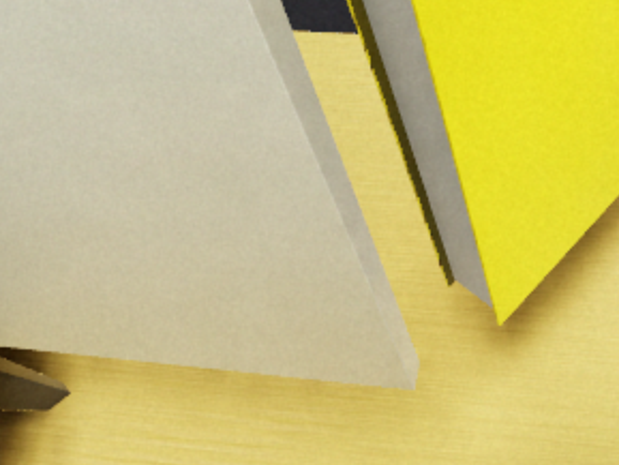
Where along the depth axis is point (183, 20), counting from the camera?
about 264 mm
What distance is point (236, 159) from the camera at?
about 320 mm
How far back from the lens is point (564, 292)?
about 623 mm
How far does point (433, 406) lie from the point of view of this shot?
about 609 mm
How far from point (564, 292) is point (433, 406)?
about 111 mm
Between point (255, 33) and point (341, 418), how much farther out is the latter?
about 359 mm
Next, the distance between point (236, 159) and point (255, 33).
about 66 mm
If you measured straight from point (183, 20) to point (341, 418) with a ruler, what would you get?
about 397 mm
